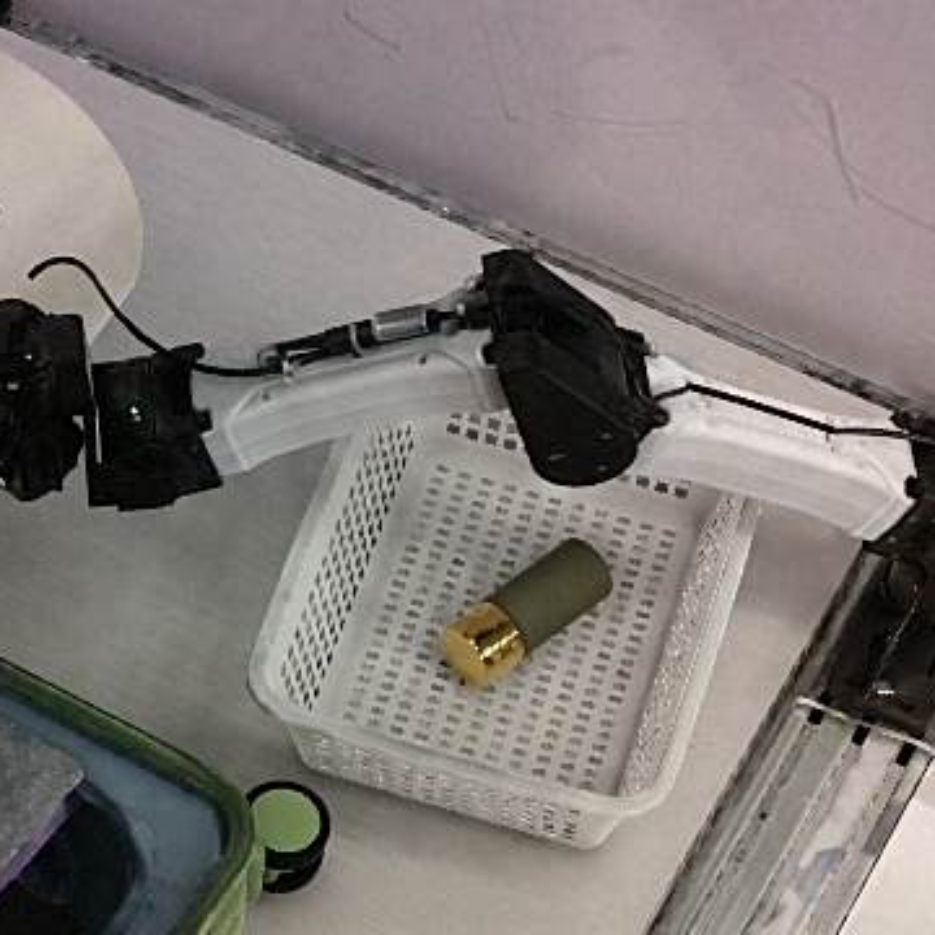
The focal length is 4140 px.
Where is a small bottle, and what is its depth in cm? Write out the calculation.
Location: (484, 627)
Opposite edges: (450, 667), (602, 556)
Apparent size = √((602 - 450)² + (667 - 556)²) = 188 px
Physical size ≈ 12.0 cm
Distance = focal length · physical size / apparent size = 4140 · 12.0 / 188 = 264.3 cm
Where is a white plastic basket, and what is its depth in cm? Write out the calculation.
Location: (658, 510)
Opposite edges: (291, 550), (706, 688)
Apparent size = √((706 - 291)² + (688 - 550)²) = 437 px
Physical size ≈ 26.6 cm
Distance = focal length · physical size / apparent size = 4140 · 26.6 / 437 = 252.0 cm
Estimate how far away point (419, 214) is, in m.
2.849
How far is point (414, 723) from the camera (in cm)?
259.3
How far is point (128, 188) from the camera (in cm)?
259.8
